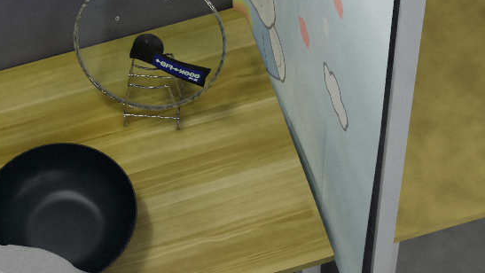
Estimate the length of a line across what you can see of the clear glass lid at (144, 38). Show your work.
Real size ≈ 30.3 cm
Edge pixels: (73, 36), (225, 41)
Size in pixels = sqrt((225 - 73)^2 + (41 - 36)^2) = 152 px
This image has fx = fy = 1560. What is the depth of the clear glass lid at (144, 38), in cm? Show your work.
Depth = focal length * real size / size in pixels = 1560 * 30.3 / 152 = 311.0 cm
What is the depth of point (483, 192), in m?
3.07
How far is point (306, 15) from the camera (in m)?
2.76
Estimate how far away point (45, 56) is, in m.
3.28
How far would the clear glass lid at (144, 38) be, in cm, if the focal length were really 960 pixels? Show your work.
Depth = focal length * real size / size in pixels = 960 * 30.3 / 152 = 191.4 cm
